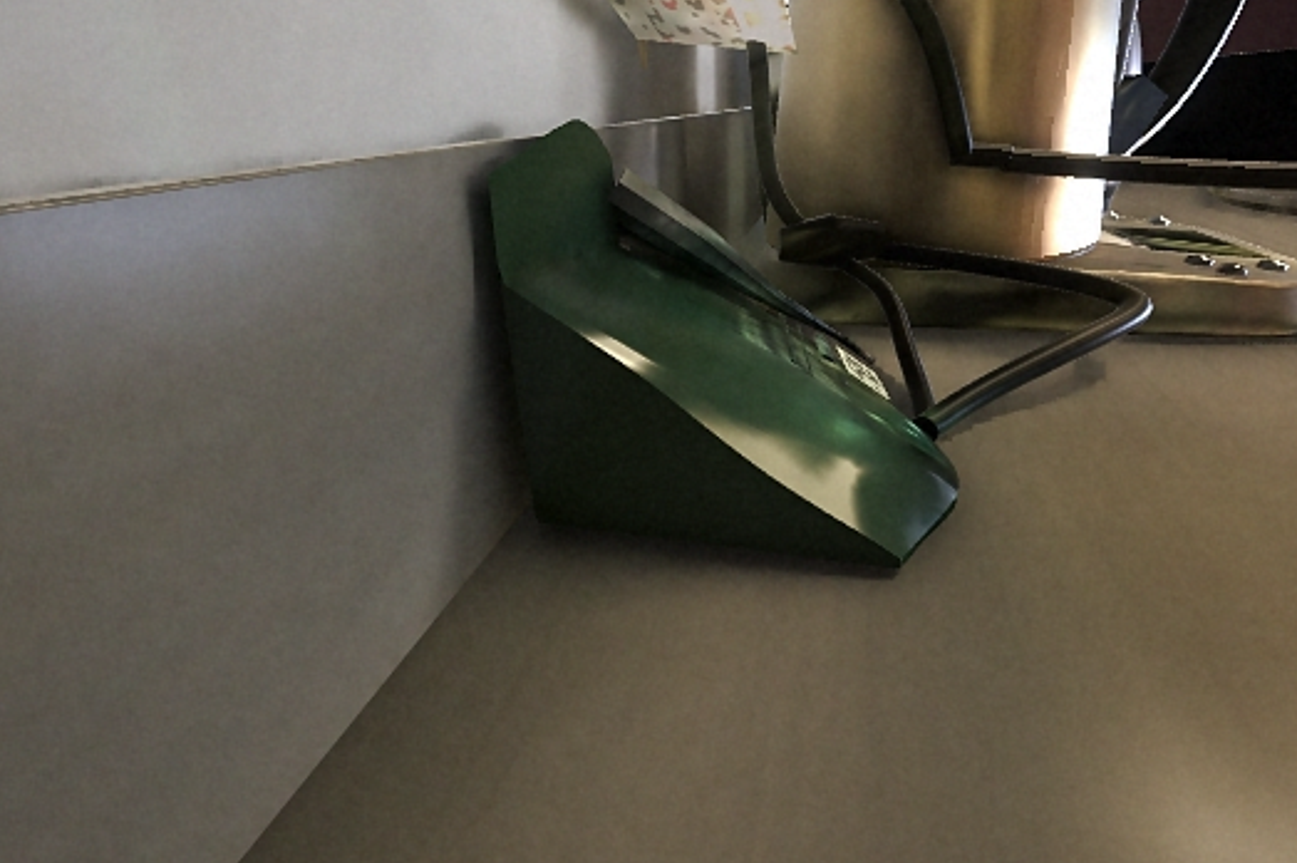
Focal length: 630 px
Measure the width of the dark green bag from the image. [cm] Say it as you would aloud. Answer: Eleven centimetres
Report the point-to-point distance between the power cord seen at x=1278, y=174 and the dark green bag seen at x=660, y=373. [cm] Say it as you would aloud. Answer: Twenty-six centimetres
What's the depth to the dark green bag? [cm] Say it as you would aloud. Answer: Fifteen centimetres
